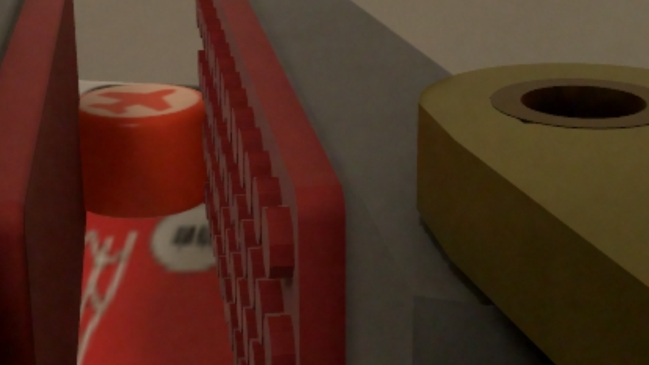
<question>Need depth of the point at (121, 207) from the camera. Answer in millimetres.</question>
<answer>102 millimetres, roughly.</answer>
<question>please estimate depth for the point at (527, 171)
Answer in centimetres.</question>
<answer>About 3.7 centimetres from the camera.</answer>
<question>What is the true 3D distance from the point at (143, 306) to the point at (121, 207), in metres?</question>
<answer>0.039 metres</answer>
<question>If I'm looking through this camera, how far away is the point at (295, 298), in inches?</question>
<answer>Maybe 2.1 inches.</answer>
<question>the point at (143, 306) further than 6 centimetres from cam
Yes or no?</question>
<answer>Yes.</answer>
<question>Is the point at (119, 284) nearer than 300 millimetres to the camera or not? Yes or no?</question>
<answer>Yes.</answer>
